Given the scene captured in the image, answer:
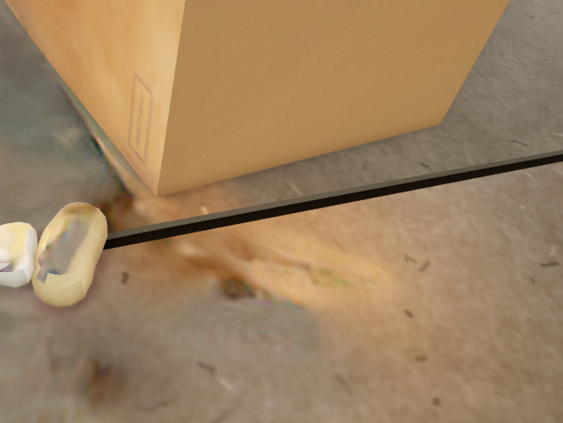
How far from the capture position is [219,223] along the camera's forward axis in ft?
1.808

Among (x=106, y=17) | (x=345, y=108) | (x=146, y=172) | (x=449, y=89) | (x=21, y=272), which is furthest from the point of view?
(x=449, y=89)

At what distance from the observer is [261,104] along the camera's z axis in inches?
20.38

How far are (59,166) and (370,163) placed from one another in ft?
0.965

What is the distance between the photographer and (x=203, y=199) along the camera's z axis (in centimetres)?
54.4

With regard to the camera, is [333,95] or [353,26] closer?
[353,26]

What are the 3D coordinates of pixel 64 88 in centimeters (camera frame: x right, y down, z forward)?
(-20.3, -11.5, 59.6)

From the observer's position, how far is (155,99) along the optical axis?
1.560ft

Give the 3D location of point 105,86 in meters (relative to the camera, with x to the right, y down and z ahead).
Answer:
(-0.148, -0.105, 0.535)

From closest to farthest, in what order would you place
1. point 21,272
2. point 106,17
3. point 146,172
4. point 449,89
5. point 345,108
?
point 21,272
point 106,17
point 146,172
point 345,108
point 449,89

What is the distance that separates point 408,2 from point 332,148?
0.160 m

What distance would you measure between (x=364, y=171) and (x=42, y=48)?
1.096 ft

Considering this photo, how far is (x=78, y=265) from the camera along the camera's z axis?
425mm

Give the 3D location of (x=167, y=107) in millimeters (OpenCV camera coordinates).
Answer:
(-83, -76, 465)

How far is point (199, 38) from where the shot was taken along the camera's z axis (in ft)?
1.411

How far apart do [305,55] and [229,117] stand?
0.253 ft

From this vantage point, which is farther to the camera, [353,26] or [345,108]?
[345,108]

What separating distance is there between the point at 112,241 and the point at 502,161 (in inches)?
17.12

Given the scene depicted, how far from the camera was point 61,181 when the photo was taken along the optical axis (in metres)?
0.520

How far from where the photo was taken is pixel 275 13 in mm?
452

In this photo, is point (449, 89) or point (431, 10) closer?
point (431, 10)

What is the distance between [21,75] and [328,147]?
296 millimetres

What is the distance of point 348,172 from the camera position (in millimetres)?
617
